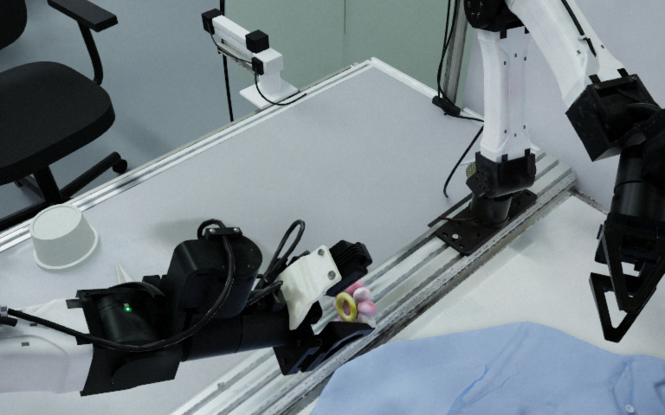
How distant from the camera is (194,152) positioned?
1.19m

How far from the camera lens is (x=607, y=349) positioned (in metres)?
0.89

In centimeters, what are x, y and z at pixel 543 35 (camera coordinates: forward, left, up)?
(75.7, -25.8, 21.1)

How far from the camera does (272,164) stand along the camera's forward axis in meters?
1.17

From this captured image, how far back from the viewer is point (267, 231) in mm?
1044

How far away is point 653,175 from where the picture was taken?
642 millimetres

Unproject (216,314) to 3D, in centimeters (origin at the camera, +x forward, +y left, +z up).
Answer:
(52.5, 9.8, -9.1)

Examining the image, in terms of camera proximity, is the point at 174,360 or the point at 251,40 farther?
the point at 251,40

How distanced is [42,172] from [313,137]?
1130 millimetres

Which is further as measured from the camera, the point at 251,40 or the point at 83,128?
the point at 83,128

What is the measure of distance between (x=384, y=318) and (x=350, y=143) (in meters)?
0.42

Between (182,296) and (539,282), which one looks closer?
(182,296)

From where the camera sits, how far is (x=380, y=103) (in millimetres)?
1312

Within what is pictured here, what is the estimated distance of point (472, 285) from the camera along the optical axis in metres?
0.97

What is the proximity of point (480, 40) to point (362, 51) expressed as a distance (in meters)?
1.22

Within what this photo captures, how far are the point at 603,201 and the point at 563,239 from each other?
0.489ft

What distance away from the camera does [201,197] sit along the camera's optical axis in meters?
1.10
